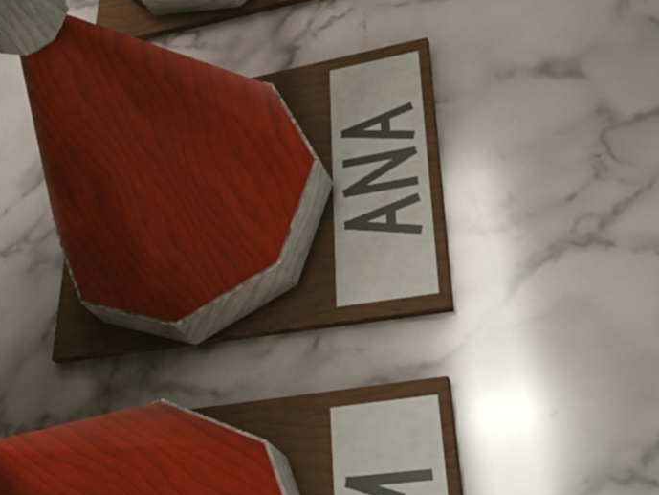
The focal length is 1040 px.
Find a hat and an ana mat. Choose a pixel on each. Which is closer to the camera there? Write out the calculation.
Hat: at (160, 222), depth ≈ 35.0 cm
Ana mat: at (379, 139), depth ≈ 39.5 cm
Depths: 35.0 < 39.5
Answer: hat
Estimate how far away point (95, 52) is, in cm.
32.4
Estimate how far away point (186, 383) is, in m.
0.382
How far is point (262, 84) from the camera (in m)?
0.401
